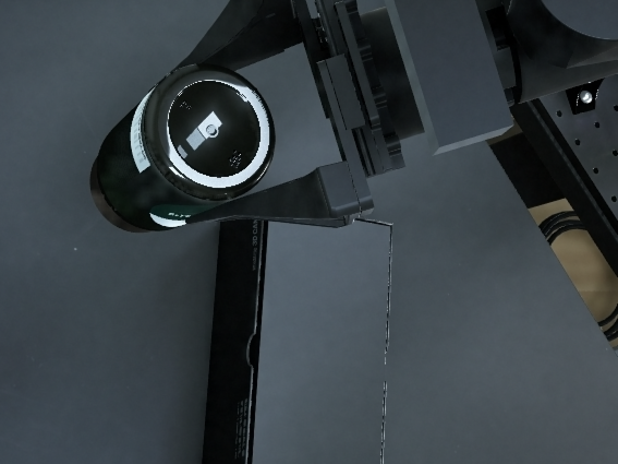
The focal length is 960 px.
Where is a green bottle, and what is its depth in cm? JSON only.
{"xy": [223, 142], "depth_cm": 43.5}
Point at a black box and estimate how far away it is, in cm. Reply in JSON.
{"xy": [230, 273], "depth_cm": 67.0}
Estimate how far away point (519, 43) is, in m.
0.37
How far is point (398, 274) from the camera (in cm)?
75.4
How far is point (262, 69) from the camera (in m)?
0.74
